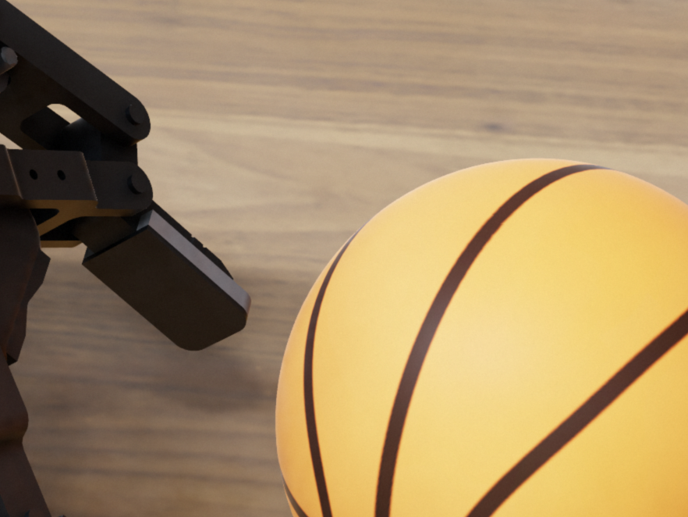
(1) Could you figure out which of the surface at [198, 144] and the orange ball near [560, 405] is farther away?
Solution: the surface at [198, 144]
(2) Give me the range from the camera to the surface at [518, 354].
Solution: ~22.7 inches
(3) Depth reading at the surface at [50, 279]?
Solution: ~29.5 inches
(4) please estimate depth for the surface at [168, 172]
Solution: ~30.4 inches
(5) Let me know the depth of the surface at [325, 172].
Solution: ~30.3 inches
